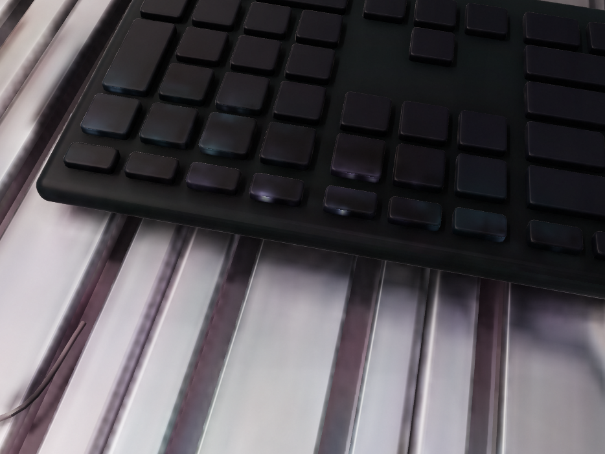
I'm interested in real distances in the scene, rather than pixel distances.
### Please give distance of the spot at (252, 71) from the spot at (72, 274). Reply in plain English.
Best guess: 3.6 inches.

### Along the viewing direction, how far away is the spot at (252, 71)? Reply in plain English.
It's 8.6 inches away.

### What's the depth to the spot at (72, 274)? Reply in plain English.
Depth: 7.6 inches.

